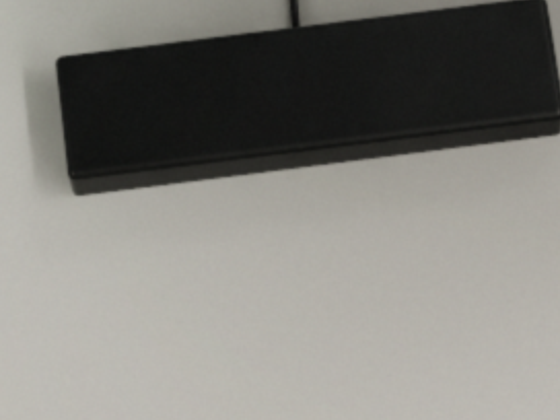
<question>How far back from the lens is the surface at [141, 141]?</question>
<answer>approximately 5.8 ft</answer>
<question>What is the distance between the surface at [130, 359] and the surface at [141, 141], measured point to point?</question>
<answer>approximately 0.4 ft</answer>
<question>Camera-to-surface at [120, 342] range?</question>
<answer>approximately 5.8 ft</answer>
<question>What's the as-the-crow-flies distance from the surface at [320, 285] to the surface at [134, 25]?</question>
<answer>approximately 0.6 ft</answer>
